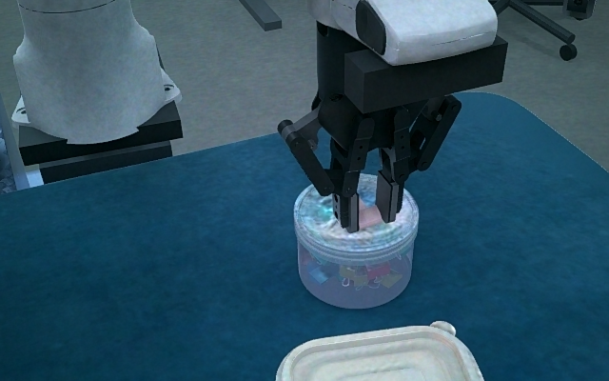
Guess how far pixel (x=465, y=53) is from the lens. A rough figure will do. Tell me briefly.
40 centimetres from the camera.

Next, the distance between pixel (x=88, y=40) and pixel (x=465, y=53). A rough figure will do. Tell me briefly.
I get 44 centimetres.

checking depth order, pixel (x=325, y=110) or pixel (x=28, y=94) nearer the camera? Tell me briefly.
Looks like pixel (x=325, y=110).

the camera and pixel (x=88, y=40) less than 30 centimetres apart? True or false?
False

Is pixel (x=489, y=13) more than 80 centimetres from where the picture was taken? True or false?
False

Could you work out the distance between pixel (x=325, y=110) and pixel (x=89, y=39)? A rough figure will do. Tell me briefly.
approx 34 centimetres

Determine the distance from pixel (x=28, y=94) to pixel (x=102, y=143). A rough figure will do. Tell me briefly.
About 9 centimetres, straight-line.

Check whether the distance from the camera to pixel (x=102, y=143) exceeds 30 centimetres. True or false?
True

